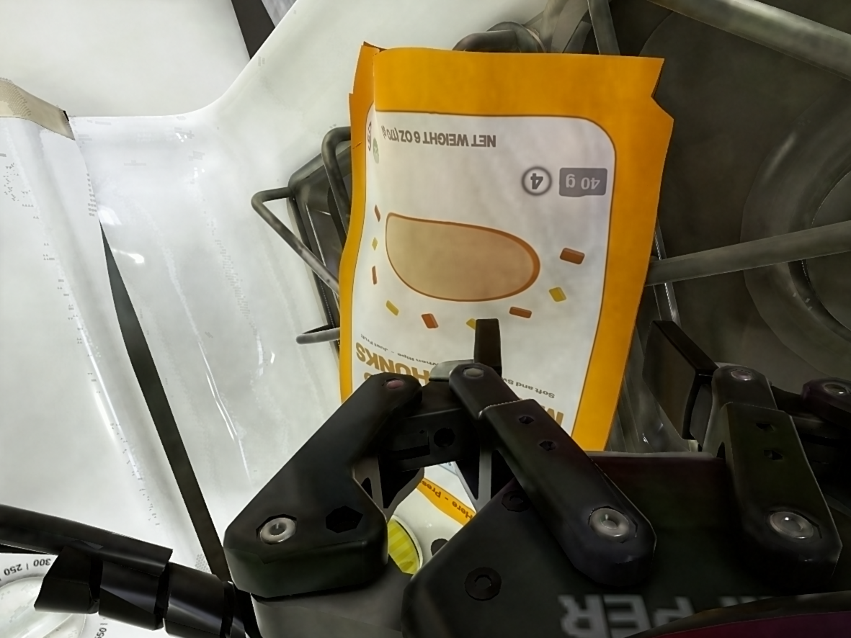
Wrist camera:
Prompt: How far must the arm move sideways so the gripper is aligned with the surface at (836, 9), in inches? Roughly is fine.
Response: 3 right

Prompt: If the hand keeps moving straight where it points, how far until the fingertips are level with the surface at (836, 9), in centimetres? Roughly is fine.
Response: 3

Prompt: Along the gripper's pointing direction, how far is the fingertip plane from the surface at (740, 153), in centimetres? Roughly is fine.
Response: 4

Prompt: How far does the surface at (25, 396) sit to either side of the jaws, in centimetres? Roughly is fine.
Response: 28 left

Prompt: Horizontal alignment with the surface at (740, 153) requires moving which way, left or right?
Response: right

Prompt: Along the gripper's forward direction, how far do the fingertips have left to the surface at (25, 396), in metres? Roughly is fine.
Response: 0.09

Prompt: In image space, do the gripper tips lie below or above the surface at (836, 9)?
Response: below

